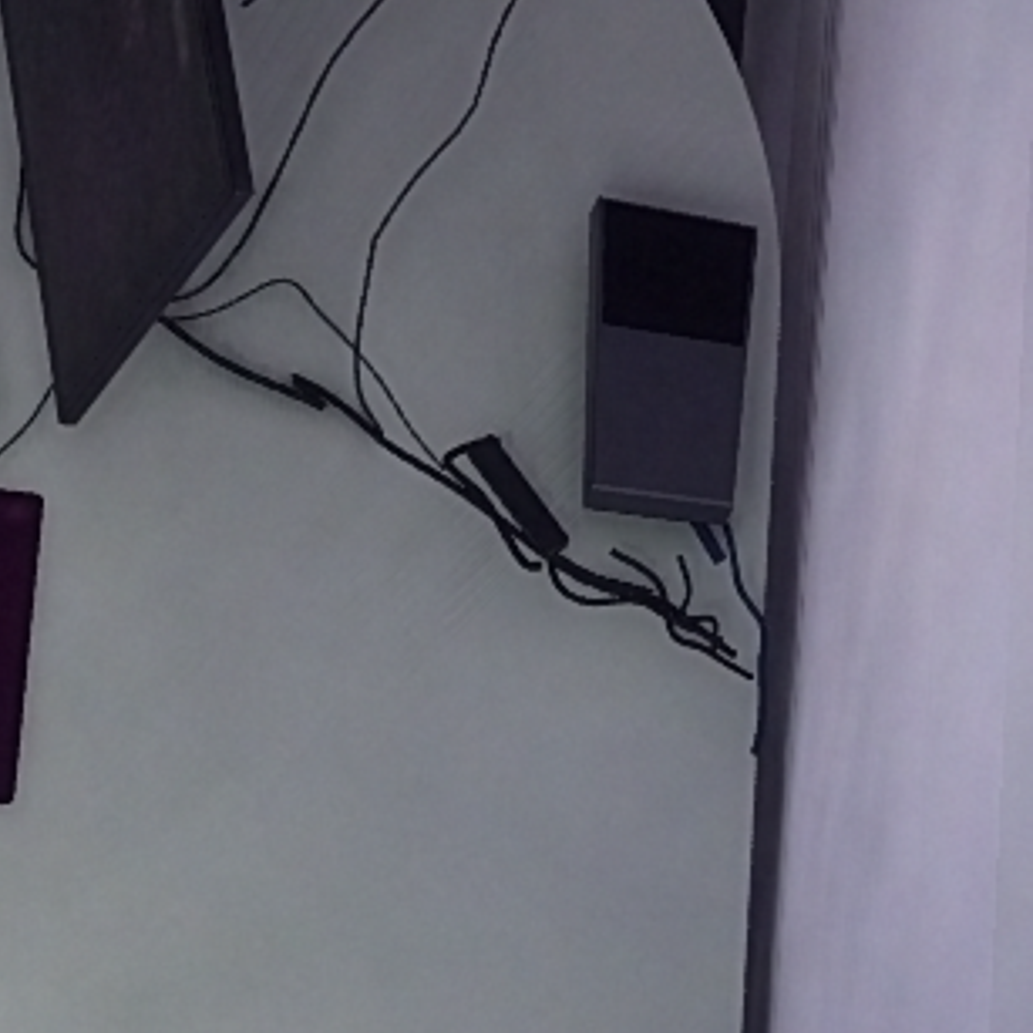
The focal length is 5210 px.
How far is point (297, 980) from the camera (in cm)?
374.7
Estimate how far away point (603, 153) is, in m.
4.075
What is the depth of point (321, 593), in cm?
389.2
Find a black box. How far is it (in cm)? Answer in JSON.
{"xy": [678, 445], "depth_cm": 389.5}
